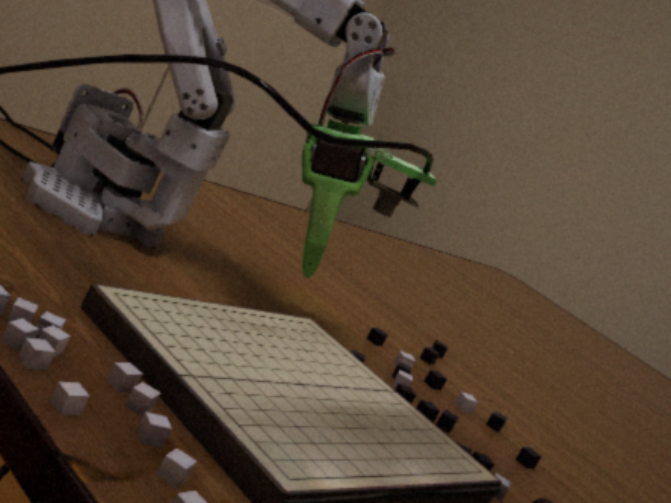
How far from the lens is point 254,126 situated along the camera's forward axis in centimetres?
184.4

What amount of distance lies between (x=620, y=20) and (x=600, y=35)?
0.05 metres

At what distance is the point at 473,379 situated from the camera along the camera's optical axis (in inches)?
30.55

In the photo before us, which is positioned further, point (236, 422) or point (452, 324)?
point (452, 324)

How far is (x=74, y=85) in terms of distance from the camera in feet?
5.07

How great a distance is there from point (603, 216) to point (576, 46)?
41.9 cm

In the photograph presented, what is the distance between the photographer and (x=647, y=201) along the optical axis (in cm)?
197.4

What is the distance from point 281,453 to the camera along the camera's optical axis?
1.415 ft

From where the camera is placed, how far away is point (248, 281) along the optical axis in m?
0.72

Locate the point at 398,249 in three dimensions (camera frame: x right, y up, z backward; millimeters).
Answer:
(81, 2, -1175)

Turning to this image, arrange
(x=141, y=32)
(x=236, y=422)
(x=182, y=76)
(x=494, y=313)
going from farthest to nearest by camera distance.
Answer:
(x=141, y=32), (x=494, y=313), (x=182, y=76), (x=236, y=422)

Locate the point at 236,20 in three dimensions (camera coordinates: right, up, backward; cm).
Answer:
(-18.3, 42.8, -169.3)

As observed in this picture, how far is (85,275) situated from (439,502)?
0.25 metres

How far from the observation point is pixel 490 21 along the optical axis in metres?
2.31

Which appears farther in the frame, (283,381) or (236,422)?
(283,381)

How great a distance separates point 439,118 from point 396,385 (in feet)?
5.84

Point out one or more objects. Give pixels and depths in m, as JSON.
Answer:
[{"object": "white cube", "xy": [139, 398], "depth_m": 0.432}, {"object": "game board", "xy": [336, 422], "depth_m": 0.499}]

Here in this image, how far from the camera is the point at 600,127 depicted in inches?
81.54
